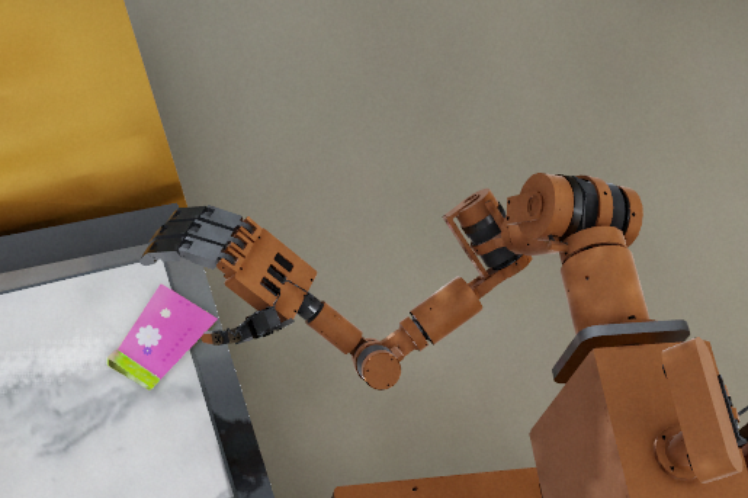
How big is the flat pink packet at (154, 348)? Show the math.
Physical size: about 20.8 cm
Opposite edges: (131, 380), (189, 300)
Apparent size = sqrt((189 - 131)^2 + (380 - 300)^2) = 99 px
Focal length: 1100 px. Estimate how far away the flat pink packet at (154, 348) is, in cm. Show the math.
Distance = focal length * physical size / apparent size = 1100 * 20.8 / 99 = 231.1 cm
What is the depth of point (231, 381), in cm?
220.1
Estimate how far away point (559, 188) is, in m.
1.502
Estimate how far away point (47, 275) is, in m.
2.229
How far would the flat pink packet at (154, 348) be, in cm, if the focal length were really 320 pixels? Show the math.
Distance = focal length * physical size / apparent size = 320 * 20.8 / 99 = 67.2 cm
